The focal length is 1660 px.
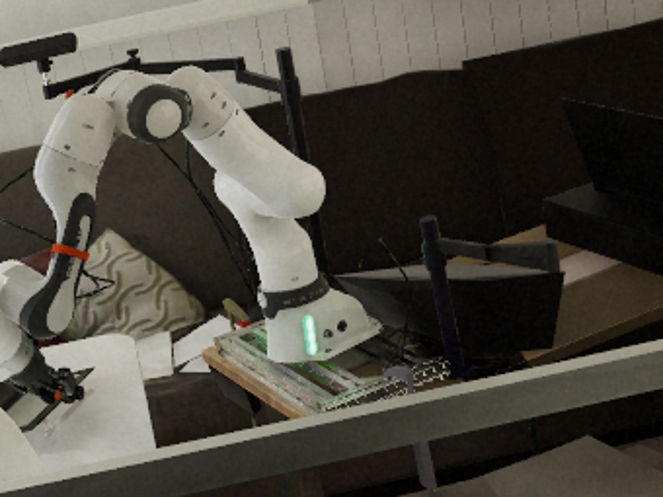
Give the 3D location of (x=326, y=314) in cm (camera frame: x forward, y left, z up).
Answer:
(317.2, 0.9, -12.6)

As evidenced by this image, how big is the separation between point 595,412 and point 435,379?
4.377ft

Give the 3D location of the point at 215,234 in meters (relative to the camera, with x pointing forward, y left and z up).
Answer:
(4.656, 0.325, 0.038)

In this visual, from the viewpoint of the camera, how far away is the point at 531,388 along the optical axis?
204.1 centimetres

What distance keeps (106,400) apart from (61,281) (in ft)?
1.784

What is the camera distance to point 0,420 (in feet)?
9.013

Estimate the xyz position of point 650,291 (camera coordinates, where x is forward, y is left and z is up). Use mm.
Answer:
(3334, -630, -86)

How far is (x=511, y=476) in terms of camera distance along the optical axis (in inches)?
148.70

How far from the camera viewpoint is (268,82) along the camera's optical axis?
348.0 centimetres

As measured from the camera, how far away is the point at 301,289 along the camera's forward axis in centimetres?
314.0

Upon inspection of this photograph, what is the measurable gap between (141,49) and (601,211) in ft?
5.733

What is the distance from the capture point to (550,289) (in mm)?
3056

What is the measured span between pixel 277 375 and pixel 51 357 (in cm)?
64.5

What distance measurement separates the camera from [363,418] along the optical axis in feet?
6.602

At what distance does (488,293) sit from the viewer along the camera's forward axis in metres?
3.070

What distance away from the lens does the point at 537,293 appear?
306.3cm
